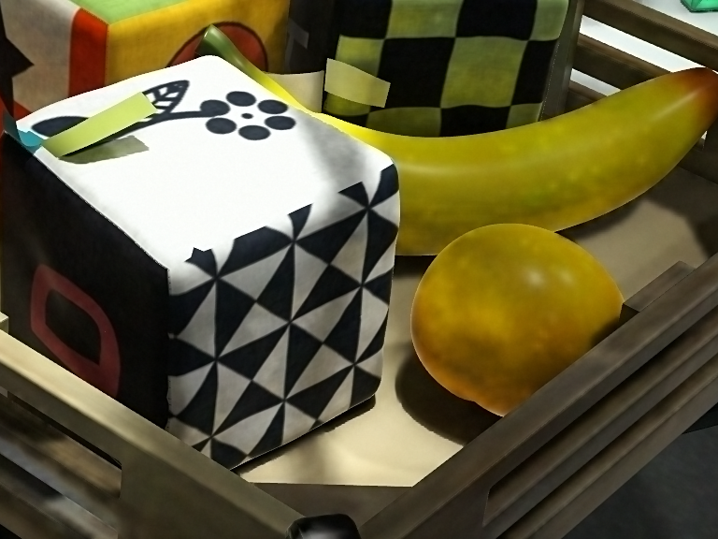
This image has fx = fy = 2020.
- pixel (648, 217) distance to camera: 67.8 centimeters
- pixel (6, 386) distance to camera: 49.8 centimeters
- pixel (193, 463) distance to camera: 47.1 centimeters
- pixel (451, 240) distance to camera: 63.0 centimeters
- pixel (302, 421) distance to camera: 55.2 centimeters
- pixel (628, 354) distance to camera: 52.6 centimeters
